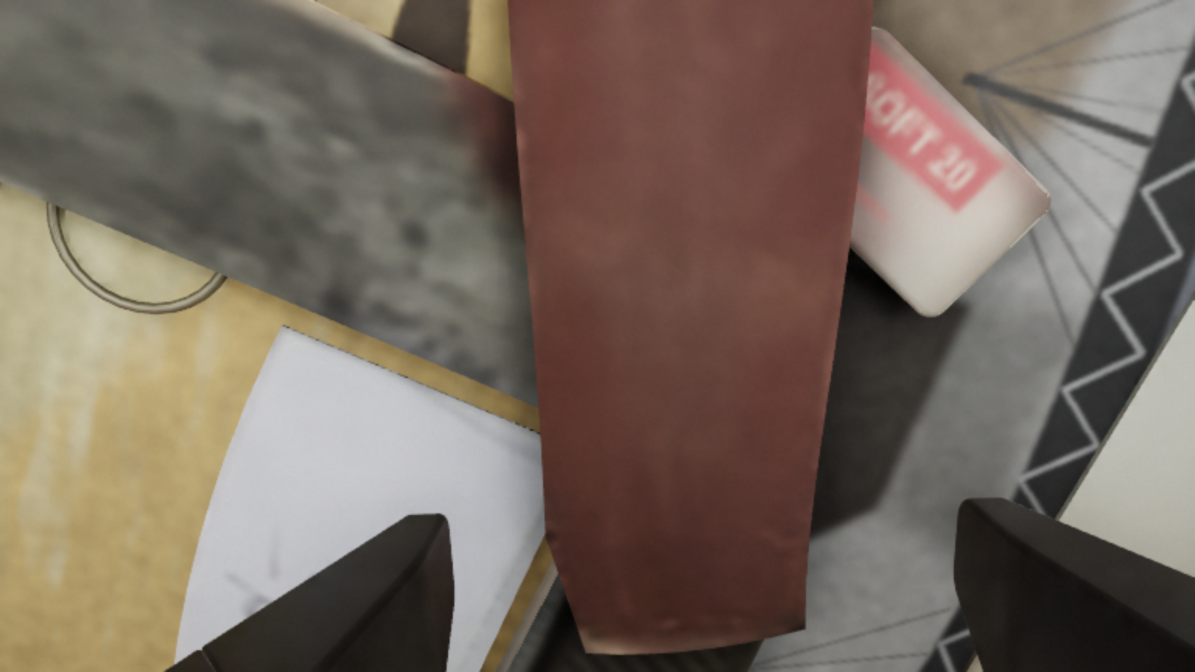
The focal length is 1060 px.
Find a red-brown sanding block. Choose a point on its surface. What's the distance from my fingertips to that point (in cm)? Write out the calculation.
Where the fingertips would meet: at (702, 554), depth ≈ 11.1 cm
Red-brown sanding block: at (711, 231), depth ≈ 12.0 cm
Forward = object depth - fingertip depth = 12.0 - 11.1 = 0.9 cm
Right of the fingertips ≈ 0.2 cm
Down from the fingertips ≈ -3.5 cm
Total distance = √(forward² + right² + down²) = √(0.9² + 0.2² + (-3.5)²) = 3.6 cm
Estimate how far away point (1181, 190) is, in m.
0.134
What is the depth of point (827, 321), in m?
0.122
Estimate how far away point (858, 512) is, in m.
0.148
